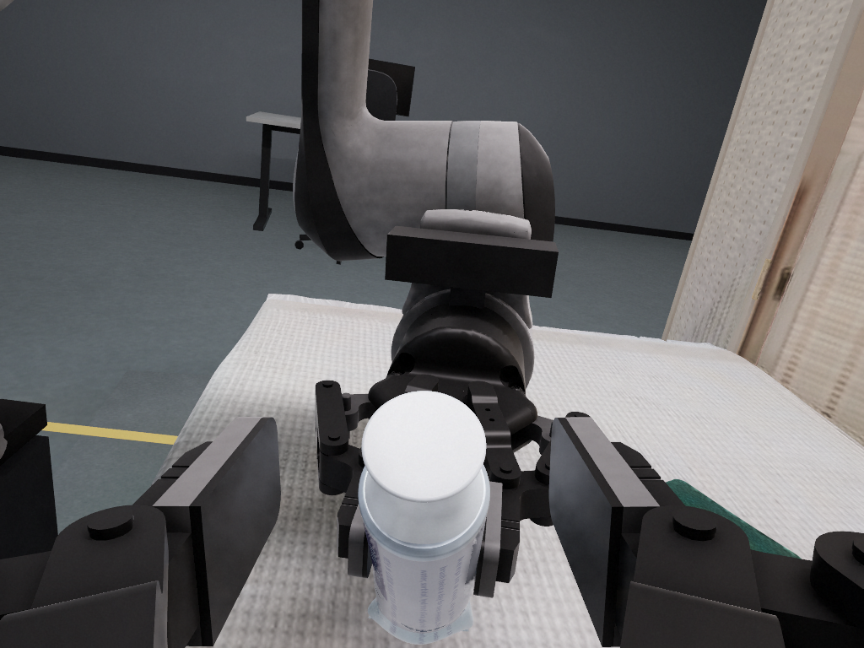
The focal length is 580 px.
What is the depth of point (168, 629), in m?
0.074
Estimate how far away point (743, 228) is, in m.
1.031
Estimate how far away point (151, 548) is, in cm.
6.8
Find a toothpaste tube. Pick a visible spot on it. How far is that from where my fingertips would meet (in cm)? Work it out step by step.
Where the fingertips would meet: at (413, 468), depth ~ 11.5 cm
Toothpaste tube: at (423, 571), depth ~ 15.9 cm
Forward = object depth - fingertip depth = 15.9 - 11.5 = 4.4 cm
Right of the fingertips ~ 0.1 cm
Down from the fingertips ~ 3.9 cm
Total distance = sqrt(forward**2 + right**2 + down**2) = sqrt(4.4**2 + 0.1**2 + 3.9**2) = 5.9 cm
